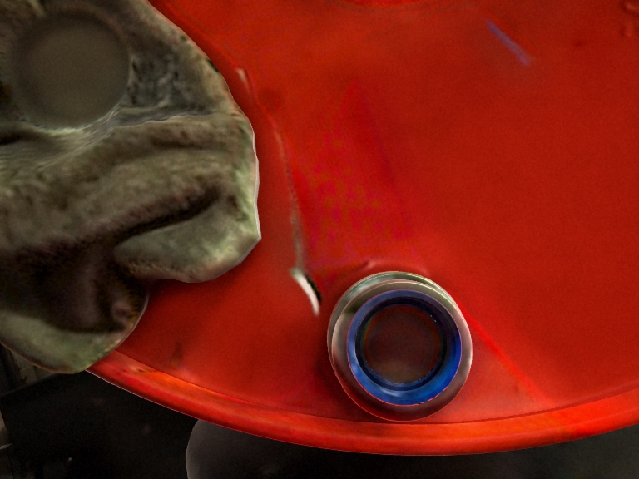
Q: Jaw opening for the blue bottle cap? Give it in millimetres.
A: 41 mm
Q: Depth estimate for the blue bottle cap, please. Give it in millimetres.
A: 174 mm
